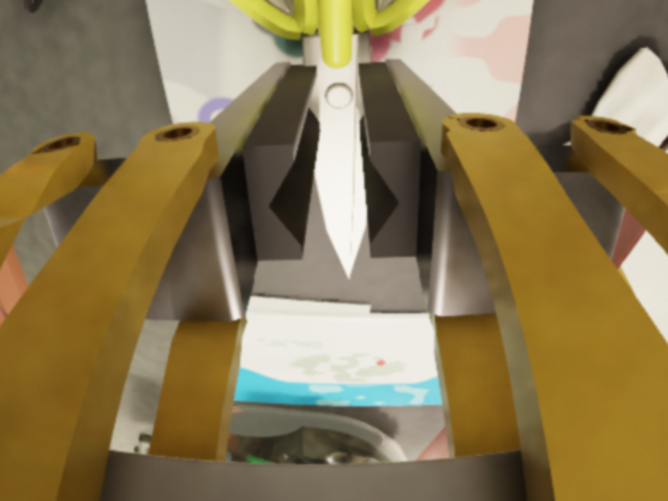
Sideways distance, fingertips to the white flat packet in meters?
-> Left by 0.007 metres
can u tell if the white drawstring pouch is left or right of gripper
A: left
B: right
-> B
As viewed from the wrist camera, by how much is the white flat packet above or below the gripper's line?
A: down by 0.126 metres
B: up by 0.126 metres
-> A
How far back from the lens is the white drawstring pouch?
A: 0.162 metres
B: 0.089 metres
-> A
